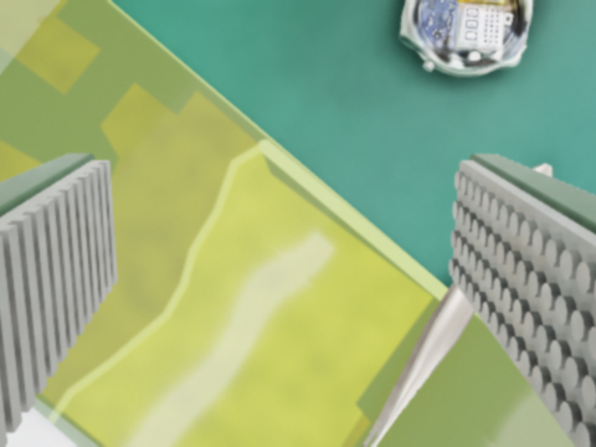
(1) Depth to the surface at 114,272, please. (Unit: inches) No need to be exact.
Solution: 5 inches.
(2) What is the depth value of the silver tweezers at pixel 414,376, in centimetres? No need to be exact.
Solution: 24 centimetres.
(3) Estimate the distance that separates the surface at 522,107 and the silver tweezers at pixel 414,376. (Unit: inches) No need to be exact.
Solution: 4 inches.
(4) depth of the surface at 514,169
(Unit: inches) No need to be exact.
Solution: 4 inches.
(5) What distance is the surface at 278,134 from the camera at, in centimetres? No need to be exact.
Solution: 25 centimetres.
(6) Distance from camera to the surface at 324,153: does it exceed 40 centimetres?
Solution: No.
